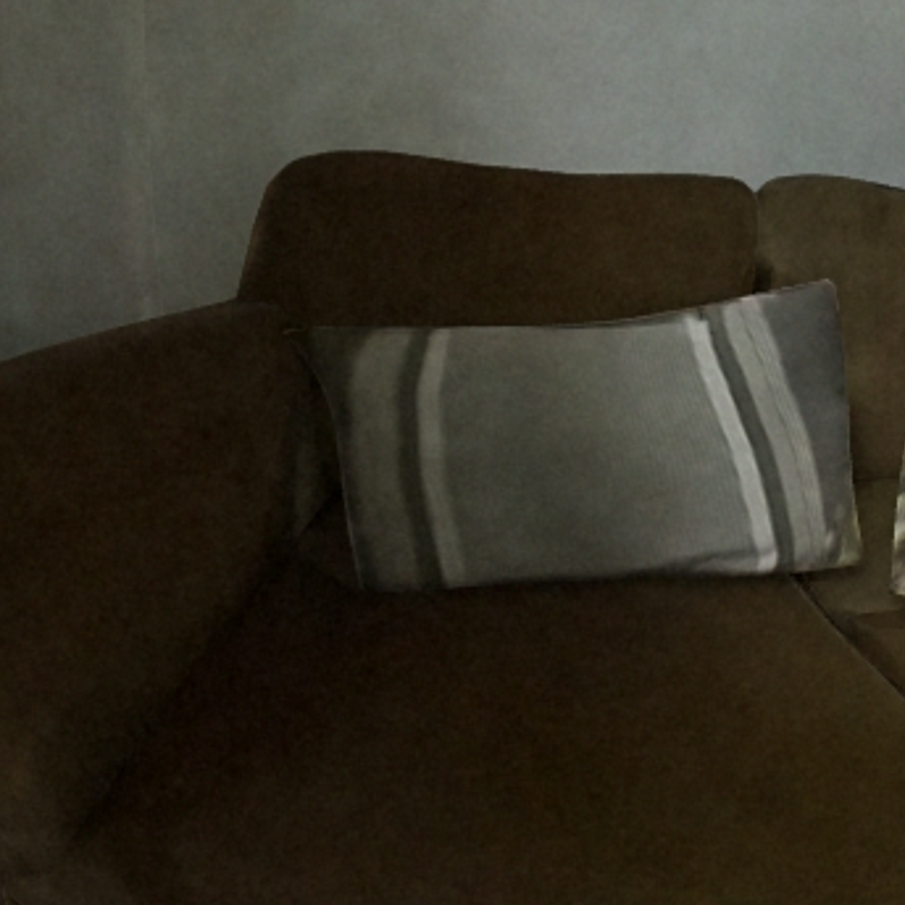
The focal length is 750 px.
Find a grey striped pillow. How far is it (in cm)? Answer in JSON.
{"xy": [495, 498], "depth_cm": 74.0}
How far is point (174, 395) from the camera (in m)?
0.623
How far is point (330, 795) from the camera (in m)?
0.468
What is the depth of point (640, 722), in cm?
50.7
